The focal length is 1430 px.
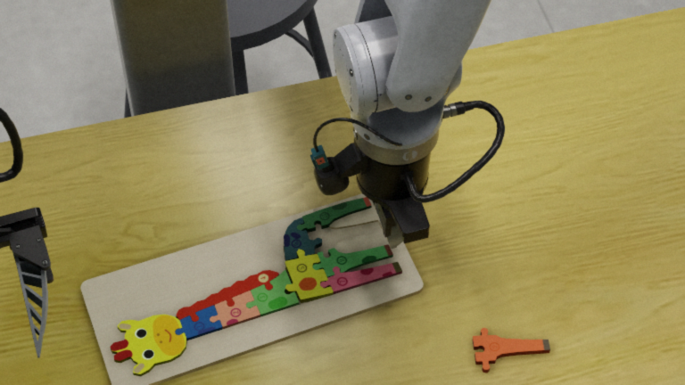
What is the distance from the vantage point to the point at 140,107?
63.82 inches

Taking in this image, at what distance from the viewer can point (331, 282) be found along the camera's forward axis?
1415 millimetres

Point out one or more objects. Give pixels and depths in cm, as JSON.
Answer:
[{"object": "giraffe puzzle board", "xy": [245, 253], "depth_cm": 144.2}]

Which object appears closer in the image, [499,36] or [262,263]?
[262,263]

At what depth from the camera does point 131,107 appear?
1658mm

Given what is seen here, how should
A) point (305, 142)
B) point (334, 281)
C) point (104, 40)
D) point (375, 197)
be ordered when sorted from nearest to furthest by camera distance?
point (375, 197) → point (334, 281) → point (305, 142) → point (104, 40)

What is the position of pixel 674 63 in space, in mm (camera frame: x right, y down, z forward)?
(372, -144, 1604)

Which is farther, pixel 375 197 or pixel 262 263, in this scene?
pixel 262 263

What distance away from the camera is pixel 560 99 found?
157.3 cm

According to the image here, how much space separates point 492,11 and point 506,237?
129.6 cm

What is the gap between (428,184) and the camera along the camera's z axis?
1502 mm

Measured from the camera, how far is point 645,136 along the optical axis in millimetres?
1540

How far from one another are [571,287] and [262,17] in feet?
2.583

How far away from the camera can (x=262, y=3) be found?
2060 mm

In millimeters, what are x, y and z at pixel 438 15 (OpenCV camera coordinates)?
(76, -140, 1129)

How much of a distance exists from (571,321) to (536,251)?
0.287ft

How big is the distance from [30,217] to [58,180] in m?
0.479

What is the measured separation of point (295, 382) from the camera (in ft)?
4.452
